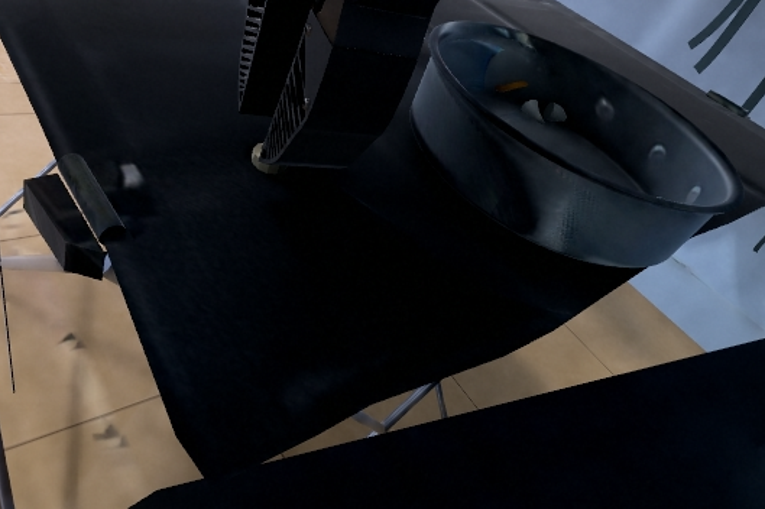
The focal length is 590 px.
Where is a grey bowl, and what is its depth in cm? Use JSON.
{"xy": [632, 152], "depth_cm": 33.7}
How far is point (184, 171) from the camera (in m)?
0.212
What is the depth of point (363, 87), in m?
0.169
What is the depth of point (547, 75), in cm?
35.2
